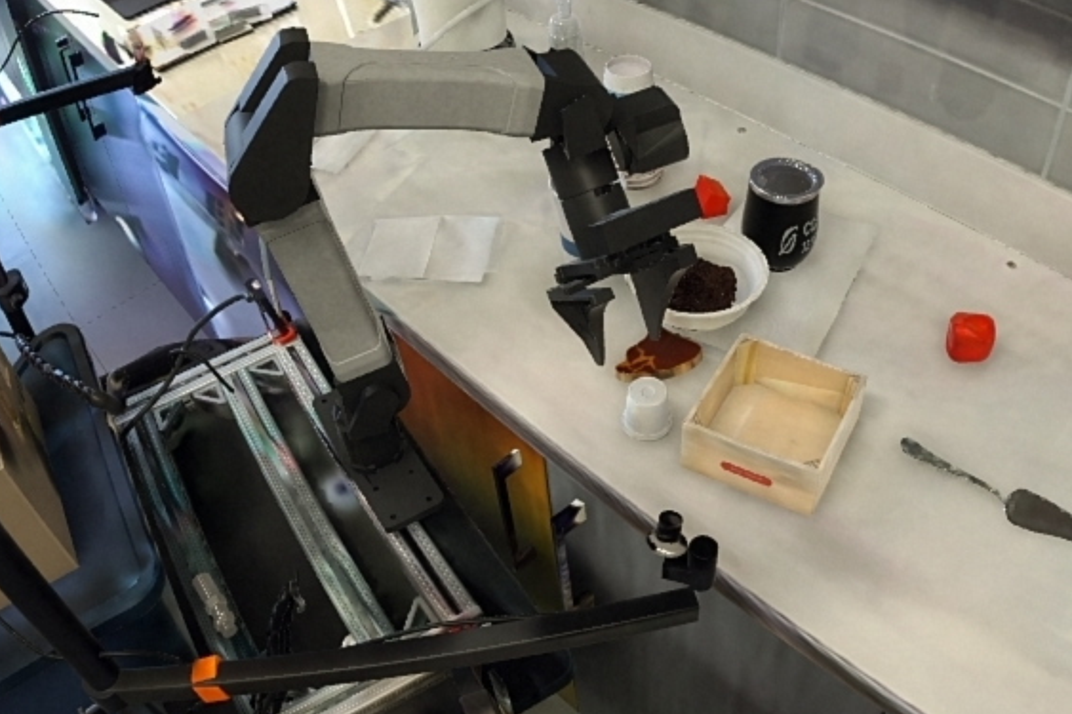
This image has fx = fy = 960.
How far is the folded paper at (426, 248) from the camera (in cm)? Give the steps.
Physical size ≈ 16.4 cm
Edges: (367, 248), (500, 248)
Size in the image = 500 - 367 = 133 px
Distance from the camera = focal length × physical size / size in the image = 960 × 16.4 / 133 = 118.4 cm
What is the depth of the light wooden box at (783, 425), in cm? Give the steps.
Physical size ≈ 14.0 cm
Edges: (703, 394), (843, 448)
Size in the image = √((843 - 703)² + (448 - 394)²) = 150 px
Distance from the camera = focal length × physical size / size in the image = 960 × 14.0 / 150 = 89.6 cm
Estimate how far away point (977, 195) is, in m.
1.166
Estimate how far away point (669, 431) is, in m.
0.921
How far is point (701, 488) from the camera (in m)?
0.874
